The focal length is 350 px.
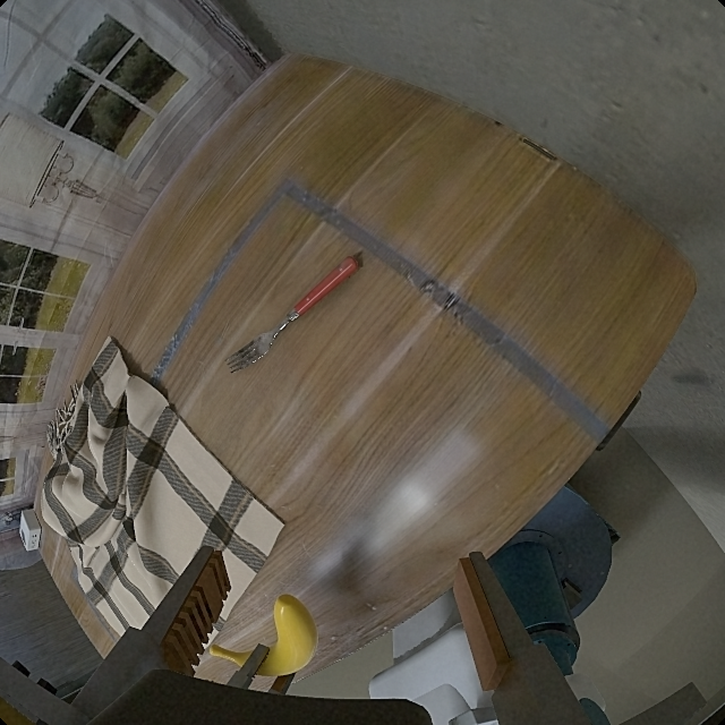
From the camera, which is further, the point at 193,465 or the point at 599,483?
the point at 599,483

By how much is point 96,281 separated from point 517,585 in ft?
3.536

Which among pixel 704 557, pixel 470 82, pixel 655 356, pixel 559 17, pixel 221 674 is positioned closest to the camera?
pixel 559 17

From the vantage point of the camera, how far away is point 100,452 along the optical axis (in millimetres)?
416

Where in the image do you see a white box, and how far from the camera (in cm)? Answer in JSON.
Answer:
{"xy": [32, 529], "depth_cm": 59.4}

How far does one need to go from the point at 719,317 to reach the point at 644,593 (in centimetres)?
133.7

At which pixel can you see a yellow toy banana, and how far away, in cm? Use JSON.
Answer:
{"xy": [296, 638], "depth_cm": 22.2}

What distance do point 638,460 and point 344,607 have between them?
3.833 feet

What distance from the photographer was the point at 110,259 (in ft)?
1.688

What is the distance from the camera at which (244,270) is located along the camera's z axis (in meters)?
0.426

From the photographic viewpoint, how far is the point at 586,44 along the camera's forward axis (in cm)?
15.7

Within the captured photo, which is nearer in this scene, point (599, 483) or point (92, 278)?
point (92, 278)

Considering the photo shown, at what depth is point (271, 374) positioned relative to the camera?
402mm

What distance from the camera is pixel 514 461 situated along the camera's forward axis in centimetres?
31.5

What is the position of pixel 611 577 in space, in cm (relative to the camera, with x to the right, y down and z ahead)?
(95.2, 82.2, 92.2)

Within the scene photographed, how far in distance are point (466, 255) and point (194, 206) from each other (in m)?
0.416

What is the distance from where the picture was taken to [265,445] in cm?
39.9

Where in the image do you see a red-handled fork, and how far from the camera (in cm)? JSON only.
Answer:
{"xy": [306, 301], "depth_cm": 38.0}

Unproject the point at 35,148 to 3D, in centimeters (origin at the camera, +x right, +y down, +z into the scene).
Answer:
(-46.1, -30.1, 27.0)

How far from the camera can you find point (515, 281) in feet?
1.069
